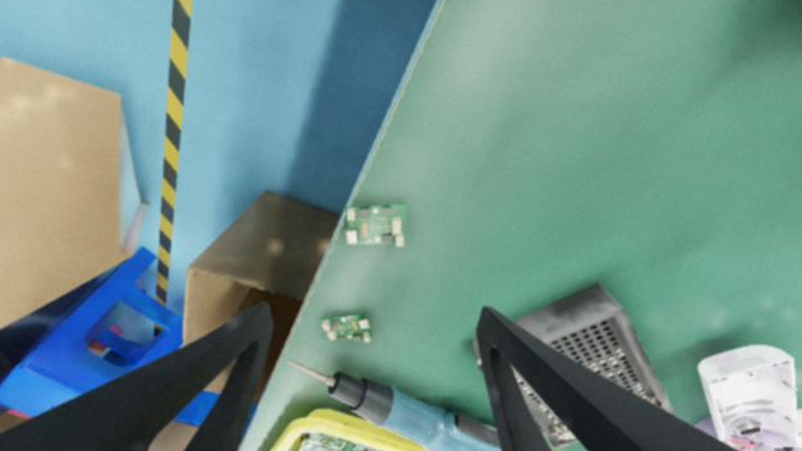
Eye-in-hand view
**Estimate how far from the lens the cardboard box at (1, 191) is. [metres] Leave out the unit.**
0.666

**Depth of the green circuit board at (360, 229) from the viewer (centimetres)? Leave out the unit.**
15.7

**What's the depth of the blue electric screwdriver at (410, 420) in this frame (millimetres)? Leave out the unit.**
220

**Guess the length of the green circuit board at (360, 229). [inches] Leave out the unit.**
1.2

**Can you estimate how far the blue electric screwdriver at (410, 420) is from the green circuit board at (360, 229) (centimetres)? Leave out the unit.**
15.9

